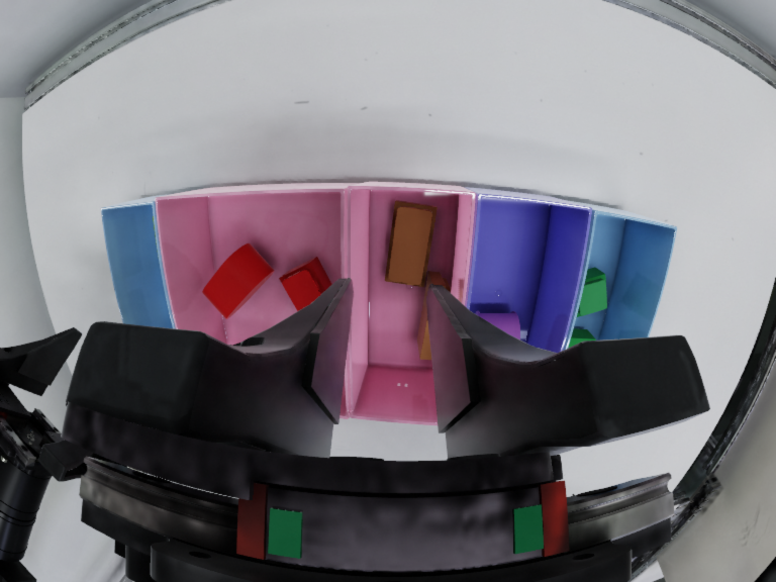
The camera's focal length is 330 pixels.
Distance from the fingertips to the brown toy brick located at column 401, row 252: 11.2 cm.
Between the light blue container located at column 122, row 234 and the red toy brick located at column 243, row 269, my fingertips are closest to the red toy brick.
Ignoring sideways offset, the surface at column 532, row 338 is ahead of the fingertips along the approach axis by 3.0 cm.
To reach the surface at column 532, row 338, the hand has to go right.
The camera is separated from the surface at column 612, row 155 by 21.9 cm.
